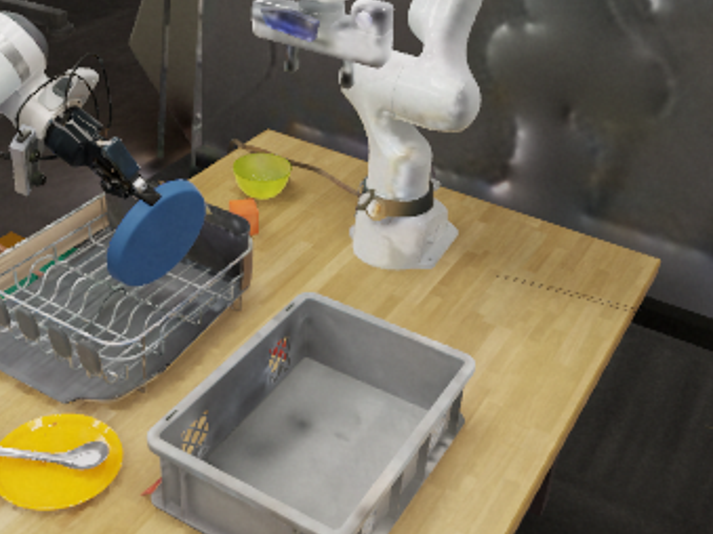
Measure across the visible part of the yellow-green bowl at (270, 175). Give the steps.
Physical size ≈ 11.2 cm
Edge pixels: (236, 176), (290, 176)
Size in pixels = 290 − 236 = 54 px
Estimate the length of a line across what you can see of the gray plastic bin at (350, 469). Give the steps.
Physical size ≈ 31.6 cm
Edge pixels: (219, 366), (411, 500)
Size in pixels = √((411 − 219)² + (500 − 366)²) = 234 px
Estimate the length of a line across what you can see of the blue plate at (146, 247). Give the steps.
Physical size ≈ 17.7 cm
Edge pixels: (112, 277), (198, 191)
Size in pixels = √((198 − 112)² + (277 − 191)²) = 122 px
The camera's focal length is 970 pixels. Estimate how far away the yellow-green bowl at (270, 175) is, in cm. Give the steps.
Distance = focal length × physical size / size in pixels = 970 × 11.2 / 54 = 201.2 cm
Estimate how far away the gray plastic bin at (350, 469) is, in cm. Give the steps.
Distance = focal length × physical size / size in pixels = 970 × 31.6 / 234 = 131.0 cm
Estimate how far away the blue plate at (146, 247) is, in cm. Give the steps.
Distance = focal length × physical size / size in pixels = 970 × 17.7 / 122 = 140.7 cm
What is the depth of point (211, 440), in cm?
134.8
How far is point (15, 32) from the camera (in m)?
1.294
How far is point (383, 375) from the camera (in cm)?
147.1
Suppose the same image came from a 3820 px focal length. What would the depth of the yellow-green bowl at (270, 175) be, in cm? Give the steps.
Distance = focal length × physical size / size in pixels = 3820 × 11.2 / 54 = 792.3 cm
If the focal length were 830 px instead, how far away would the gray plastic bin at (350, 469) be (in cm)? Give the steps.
Distance = focal length × physical size / size in pixels = 830 × 31.6 / 234 = 112.1 cm
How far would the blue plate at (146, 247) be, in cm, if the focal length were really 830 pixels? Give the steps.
Distance = focal length × physical size / size in pixels = 830 × 17.7 / 122 = 120.4 cm
